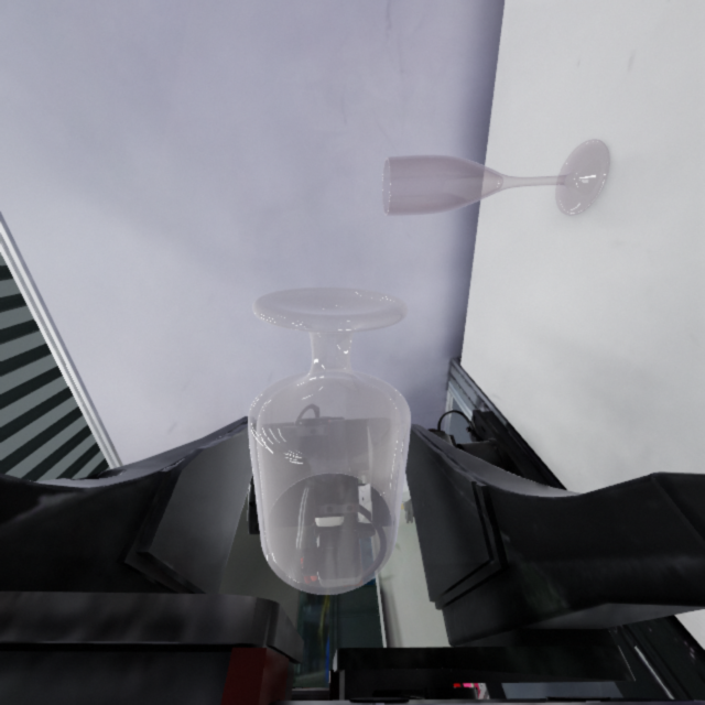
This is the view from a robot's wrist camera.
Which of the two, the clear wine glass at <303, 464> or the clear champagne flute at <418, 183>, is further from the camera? the clear champagne flute
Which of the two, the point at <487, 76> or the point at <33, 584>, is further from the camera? the point at <487, 76>
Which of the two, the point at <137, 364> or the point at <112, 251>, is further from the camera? the point at <137, 364>
